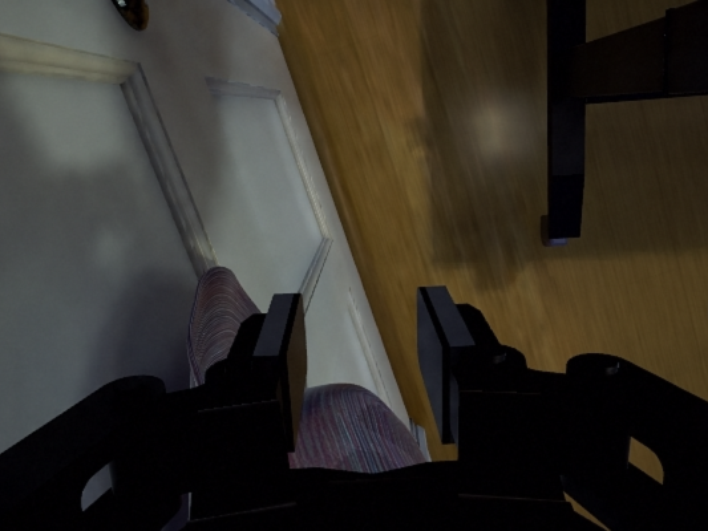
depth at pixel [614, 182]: 54.4 inches
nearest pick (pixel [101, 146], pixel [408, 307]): pixel [101, 146]
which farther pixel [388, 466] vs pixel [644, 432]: pixel [388, 466]
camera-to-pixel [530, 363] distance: 58.5 inches
